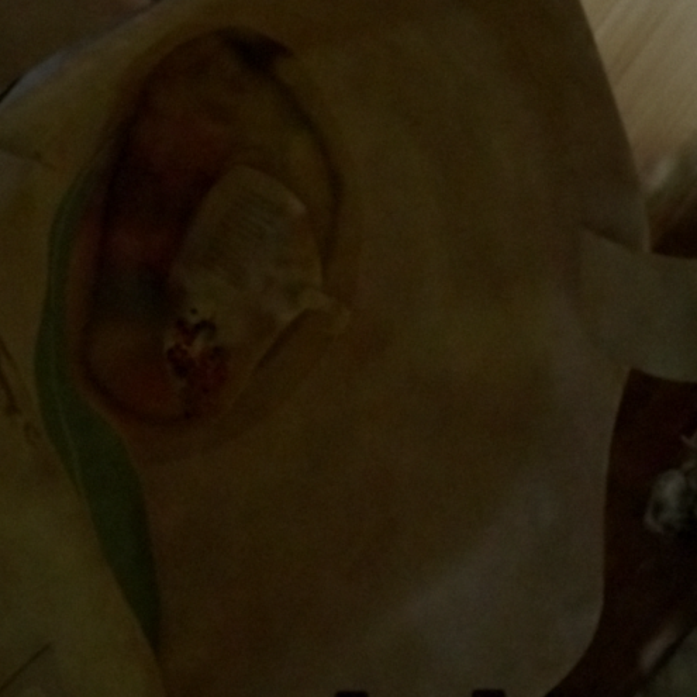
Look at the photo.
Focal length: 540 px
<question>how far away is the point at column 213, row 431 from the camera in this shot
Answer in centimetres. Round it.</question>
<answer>47</answer>
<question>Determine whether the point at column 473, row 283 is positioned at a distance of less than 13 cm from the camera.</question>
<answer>No.</answer>
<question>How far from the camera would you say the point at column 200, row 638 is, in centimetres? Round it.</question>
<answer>33</answer>
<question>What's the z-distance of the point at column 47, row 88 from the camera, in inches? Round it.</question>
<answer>3</answer>
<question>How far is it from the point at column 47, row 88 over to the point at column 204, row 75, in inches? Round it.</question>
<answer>13</answer>
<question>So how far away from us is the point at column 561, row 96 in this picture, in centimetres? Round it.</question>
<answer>11</answer>
